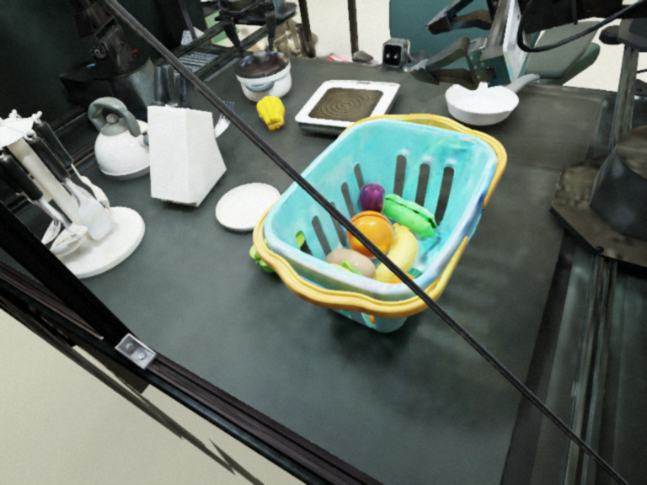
### Straight-line distance, the white knife block near x=174, y=142 to the turner near x=91, y=211? [cm]
14.9

### Which has the larger distance to the camera, the white knife block near x=174, y=142 or the spot at x=587, y=106?
spot at x=587, y=106

### Depth estimate for the pot lid near x=248, y=69, please. [cm]
77.7

### Taking 90 cm as the threshold, is the white induction cooker near x=356, y=105 beyond it from the camera? Answer yes or no.
No

### How far into the scene is the turner near x=91, y=211, counting from the camera? [cm]
52.3

### Camera distance of the spot at x=621, y=28? [cm]
77.1

### What is the distance between the white induction cooker near x=356, y=105 and the pot lid near x=248, y=69, measured point to point? [cm]
24.8

### Depth to the spot at x=553, y=328, please. [cm]
40.4

